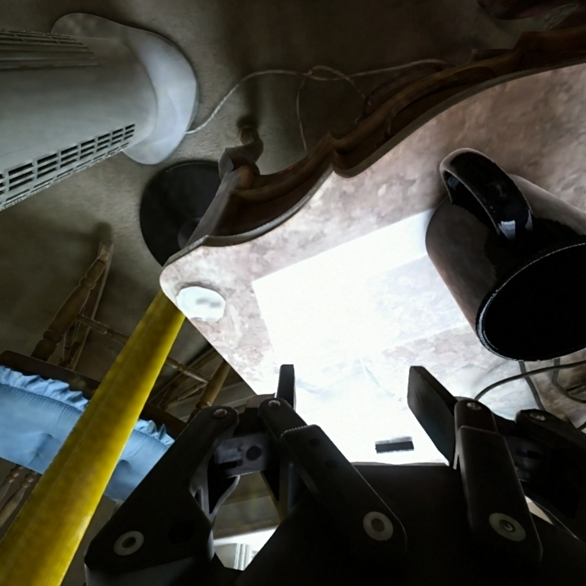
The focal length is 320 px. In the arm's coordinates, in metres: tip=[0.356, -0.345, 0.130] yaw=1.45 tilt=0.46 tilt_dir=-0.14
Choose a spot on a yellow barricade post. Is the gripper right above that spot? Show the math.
Yellow barricade post: pixel (98, 435)
Where the gripper would land: (330, 259)
Error right in the image ~ -0.247 m
Error up in the image ~ -0.213 m
Image right, in the arm's axes = (cos(yaw), sin(yaw)) = (cos(1.45), sin(1.45)) = (0.121, 0.993)
Image up, in the arm's axes = (-sin(yaw), cos(yaw)) = (-0.993, 0.121)
Move = error right * image right + error up * image up = -0.247 * (0.121, 0.993) + (-0.213) * (-0.993, 0.121) = (0.182, -0.271) m
Goal = tip + move = (0.356, -0.345) + (0.182, -0.271) = (0.538, -0.616) m
Distance to move = sqrt(0.182**2 + (-0.271)**2) = 0.326 m
Lined up (within 0.02 m)? 0.326 >= 0.02, so no
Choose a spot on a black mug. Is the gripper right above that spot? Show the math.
Black mug: pixel (474, 242)
Where the gripper would land: (330, 259)
Error right in the image ~ 0.072 m
Error up in the image ~ 0.050 m
Image right, in the arm's axes = (cos(yaw), sin(yaw)) = (cos(1.45), sin(1.45)) = (0.121, 0.993)
Image up, in the arm's axes = (-sin(yaw), cos(yaw)) = (-0.993, 0.121)
Move = error right * image right + error up * image up = 0.072 * (0.121, 0.993) + 0.050 * (-0.993, 0.121) = (-0.041, 0.078) m
Goal = tip + move = (0.356, -0.345) + (-0.041, 0.078) = (0.315, -0.267) m
Distance to move = sqrt((-0.041)**2 + 0.078**2) = 0.088 m
Lined up (within 0.02 m)? 0.088 >= 0.02, so no
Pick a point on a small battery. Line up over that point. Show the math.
Small battery: pixel (382, 448)
Where the gripper would land: (330, 259)
Error right in the image ~ 0.091 m
Error up in the image ~ -0.280 m
Image right, in the arm's axes = (cos(yaw), sin(yaw)) = (cos(1.45), sin(1.45)) = (0.121, 0.993)
Image up, in the arm's axes = (-sin(yaw), cos(yaw)) = (-0.993, 0.121)
Move = error right * image right + error up * image up = 0.091 * (0.121, 0.993) + (-0.280) * (-0.993, 0.121) = (0.289, 0.056) m
Goal = tip + move = (0.356, -0.345) + (0.289, 0.056) = (0.645, -0.289) m
Distance to move = sqrt(0.289**2 + 0.056**2) = 0.294 m
Lined up before moving (within 0.02 m)? 0.294 >= 0.02, so no
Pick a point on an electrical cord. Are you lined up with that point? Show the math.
Electrical cord: pixel (577, 364)
Where the gripper would land: (330, 259)
Error right in the image ~ 0.226 m
Error up in the image ~ -0.084 m
Image right, in the arm's axes = (cos(yaw), sin(yaw)) = (cos(1.45), sin(1.45)) = (0.121, 0.993)
Image up, in the arm's axes = (-sin(yaw), cos(yaw)) = (-0.993, 0.121)
Move = error right * image right + error up * image up = 0.226 * (0.121, 0.993) + (-0.084) * (-0.993, 0.121) = (0.111, 0.214) m
Goal = tip + move = (0.356, -0.345) + (0.111, 0.214) = (0.467, -0.131) m
Distance to move = sqrt(0.111**2 + 0.214**2) = 0.241 m
Lined up (within 0.02 m)? 0.241 >= 0.02, so no
